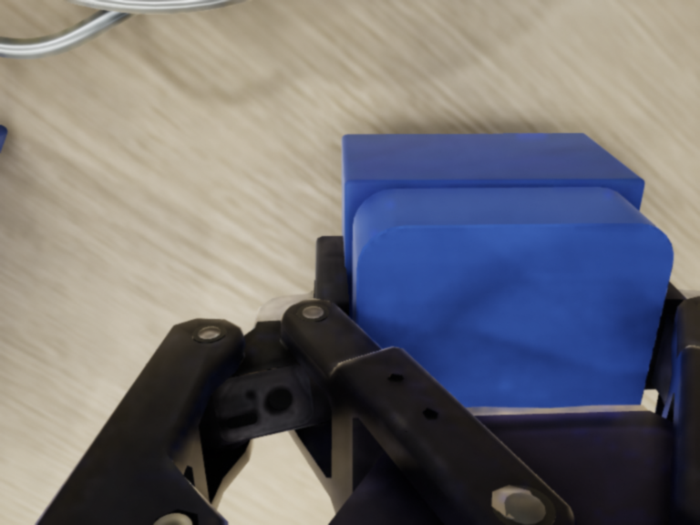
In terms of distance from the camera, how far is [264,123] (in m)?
0.183

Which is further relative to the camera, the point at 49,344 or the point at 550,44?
the point at 49,344

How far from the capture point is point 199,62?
17.6 cm

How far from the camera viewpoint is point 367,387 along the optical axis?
0.098 metres

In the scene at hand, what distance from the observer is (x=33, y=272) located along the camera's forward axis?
0.647 ft

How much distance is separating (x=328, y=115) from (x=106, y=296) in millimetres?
85

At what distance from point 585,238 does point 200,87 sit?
4.19 inches

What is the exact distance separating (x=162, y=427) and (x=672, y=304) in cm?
10.0

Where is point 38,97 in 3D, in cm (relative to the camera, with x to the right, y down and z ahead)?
(-8.1, -4.3, 17.7)

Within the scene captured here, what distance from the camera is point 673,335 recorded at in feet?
0.412

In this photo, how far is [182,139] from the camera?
184 mm

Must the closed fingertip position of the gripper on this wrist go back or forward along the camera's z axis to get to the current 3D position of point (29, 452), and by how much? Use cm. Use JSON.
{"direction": "forward", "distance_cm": 4.6}

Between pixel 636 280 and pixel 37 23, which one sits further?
pixel 37 23

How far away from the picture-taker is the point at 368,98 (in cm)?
18.1

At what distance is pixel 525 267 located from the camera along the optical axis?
0.127 metres

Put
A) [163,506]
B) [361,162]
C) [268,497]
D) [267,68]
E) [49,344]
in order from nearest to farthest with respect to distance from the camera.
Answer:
[163,506]
[361,162]
[267,68]
[49,344]
[268,497]

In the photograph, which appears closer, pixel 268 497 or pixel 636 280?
pixel 636 280

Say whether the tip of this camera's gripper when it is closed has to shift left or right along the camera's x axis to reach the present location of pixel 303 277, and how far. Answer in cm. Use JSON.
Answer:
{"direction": "left", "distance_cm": 4.3}

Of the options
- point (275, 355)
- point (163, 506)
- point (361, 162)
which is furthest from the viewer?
point (361, 162)

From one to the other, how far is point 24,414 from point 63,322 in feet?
0.122

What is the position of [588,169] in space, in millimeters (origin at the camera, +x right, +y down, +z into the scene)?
(51, -20, 147)

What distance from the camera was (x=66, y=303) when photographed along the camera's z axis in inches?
7.93

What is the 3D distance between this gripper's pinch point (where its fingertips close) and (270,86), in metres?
0.068

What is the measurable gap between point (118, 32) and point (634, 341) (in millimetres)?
141

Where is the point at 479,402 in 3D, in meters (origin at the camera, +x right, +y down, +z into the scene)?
(0.027, 0.029, 0.140)

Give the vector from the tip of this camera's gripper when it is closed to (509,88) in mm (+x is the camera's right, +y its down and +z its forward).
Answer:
(13, -46, 5)

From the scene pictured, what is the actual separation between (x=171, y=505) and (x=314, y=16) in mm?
129
